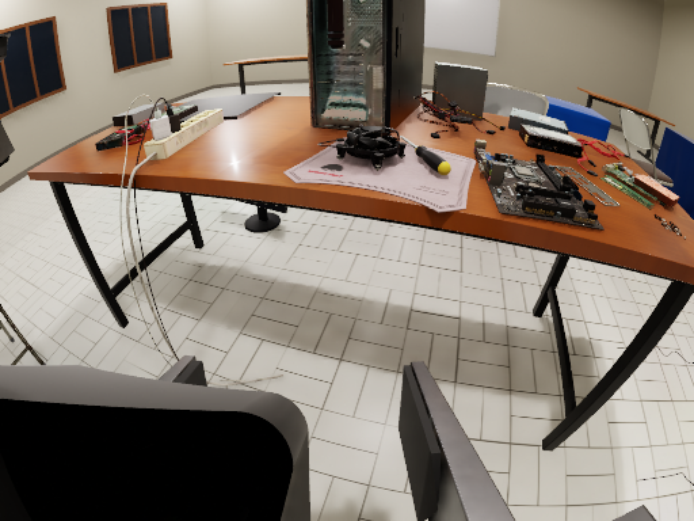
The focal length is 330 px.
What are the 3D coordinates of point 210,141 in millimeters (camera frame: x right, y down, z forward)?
(-308, -269, 682)

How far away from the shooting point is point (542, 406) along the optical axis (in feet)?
3.012

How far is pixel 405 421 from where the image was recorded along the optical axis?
0.282 feet

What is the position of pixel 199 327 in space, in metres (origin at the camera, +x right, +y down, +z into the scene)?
(-0.583, 0.266, 1.221)

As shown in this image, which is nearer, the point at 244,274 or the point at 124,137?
the point at 124,137

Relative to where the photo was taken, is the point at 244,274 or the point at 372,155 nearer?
the point at 372,155

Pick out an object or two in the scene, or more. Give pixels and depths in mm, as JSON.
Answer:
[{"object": "black cpu cooler", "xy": [389, 148], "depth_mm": 511}, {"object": "white power strip", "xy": [189, 133], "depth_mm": 675}, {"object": "black motherboard", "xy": [510, 194], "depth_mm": 446}, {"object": "silver hard disk drive", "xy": [545, 141], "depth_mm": 647}, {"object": "graphics card", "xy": [637, 182], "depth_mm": 517}]

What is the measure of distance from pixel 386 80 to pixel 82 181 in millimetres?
753

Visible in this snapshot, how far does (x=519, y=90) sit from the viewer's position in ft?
4.337

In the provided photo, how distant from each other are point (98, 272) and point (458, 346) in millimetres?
1387

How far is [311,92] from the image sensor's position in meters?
0.658

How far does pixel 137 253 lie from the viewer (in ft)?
5.334

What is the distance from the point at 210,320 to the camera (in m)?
1.252

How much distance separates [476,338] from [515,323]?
0.206 meters

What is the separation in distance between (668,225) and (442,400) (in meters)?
0.647

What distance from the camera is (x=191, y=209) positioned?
4.971 ft

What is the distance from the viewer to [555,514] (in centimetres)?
62.1

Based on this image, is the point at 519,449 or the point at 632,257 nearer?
the point at 632,257
